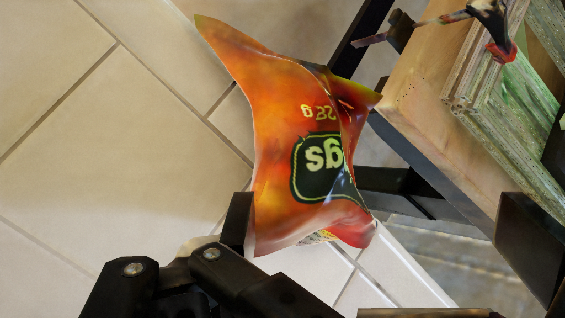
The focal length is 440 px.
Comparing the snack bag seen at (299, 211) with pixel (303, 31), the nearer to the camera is the snack bag seen at (299, 211).
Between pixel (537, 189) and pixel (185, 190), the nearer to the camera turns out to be pixel (185, 190).
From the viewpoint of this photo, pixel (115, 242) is 9.5 inches away.
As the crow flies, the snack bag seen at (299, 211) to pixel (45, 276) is 5.2 inches.
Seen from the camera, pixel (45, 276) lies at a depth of 8.8 inches.
